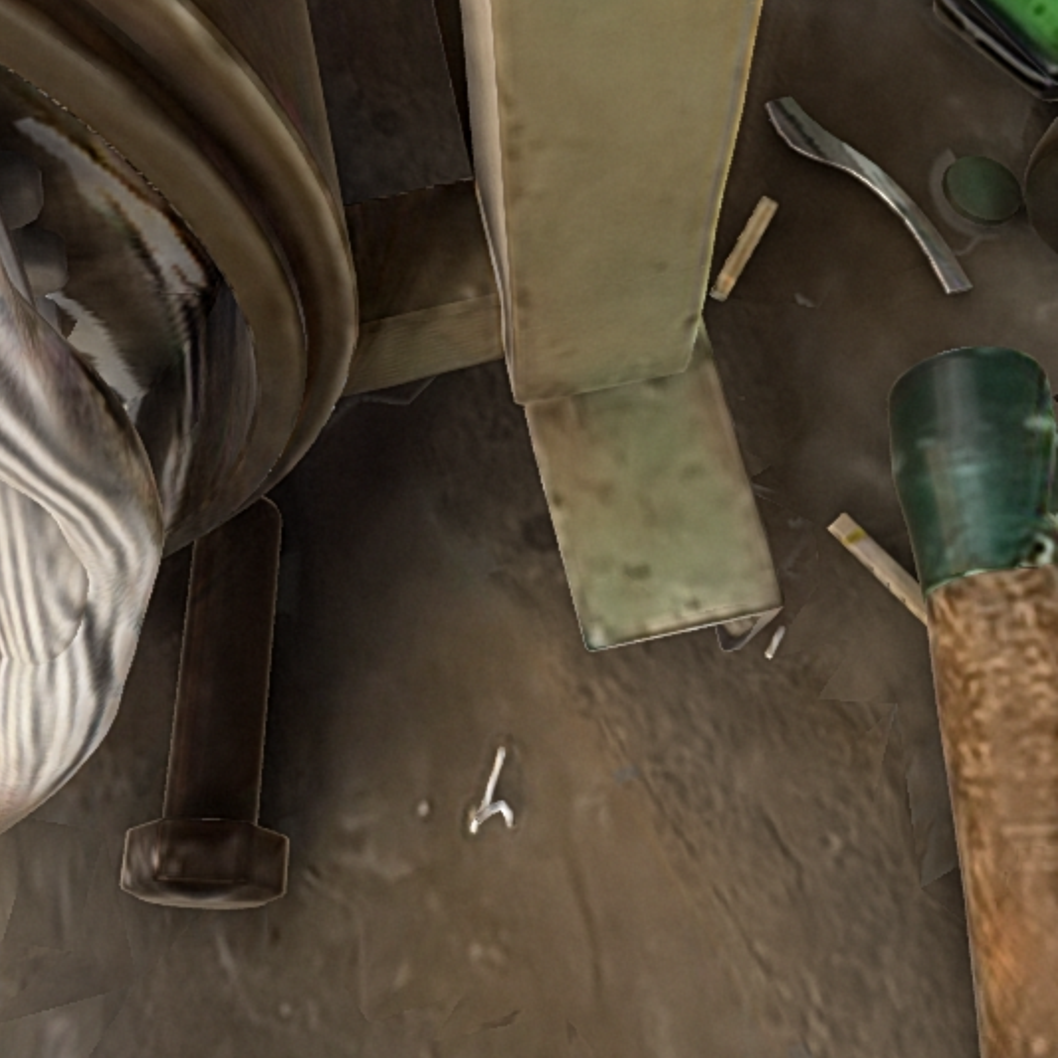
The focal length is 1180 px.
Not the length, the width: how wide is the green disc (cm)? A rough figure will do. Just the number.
2
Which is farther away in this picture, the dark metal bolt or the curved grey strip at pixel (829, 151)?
curved grey strip
